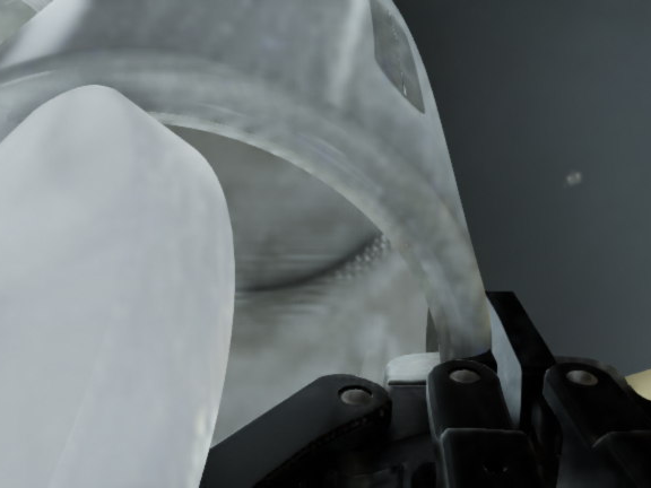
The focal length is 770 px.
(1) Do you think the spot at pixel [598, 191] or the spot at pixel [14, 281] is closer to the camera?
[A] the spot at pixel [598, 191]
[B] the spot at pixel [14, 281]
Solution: [B] the spot at pixel [14, 281]
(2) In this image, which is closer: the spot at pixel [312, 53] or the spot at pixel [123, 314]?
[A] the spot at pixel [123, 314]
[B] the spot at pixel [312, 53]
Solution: [A] the spot at pixel [123, 314]
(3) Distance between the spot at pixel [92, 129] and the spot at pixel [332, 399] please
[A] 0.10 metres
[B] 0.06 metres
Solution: [B] 0.06 metres
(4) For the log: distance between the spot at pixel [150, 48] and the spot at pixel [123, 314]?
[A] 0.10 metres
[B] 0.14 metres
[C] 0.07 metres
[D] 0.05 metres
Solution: [C] 0.07 metres
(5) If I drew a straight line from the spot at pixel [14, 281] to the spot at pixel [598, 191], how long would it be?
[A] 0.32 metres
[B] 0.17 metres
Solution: [A] 0.32 metres
